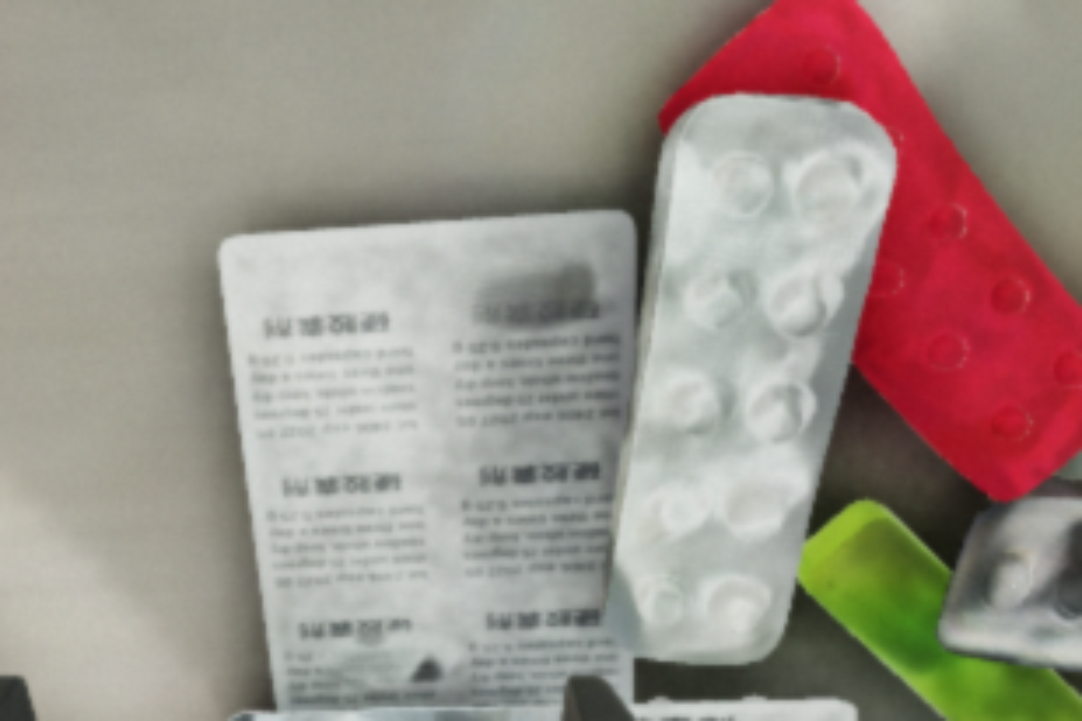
How much does the white blister pack at (719, 551) measure along its longest side? Reply in plain English.
=> I'd guess 8.6 cm.
Hey, how wide's the white blister pack at (719, 551)? Reply in plain English.
=> The white blister pack at (719, 551): about 2.8 cm.
I'd like the distance from the camera to the white blister pack at (719, 551). Reply in plain English.
=> That's 17.1 cm.
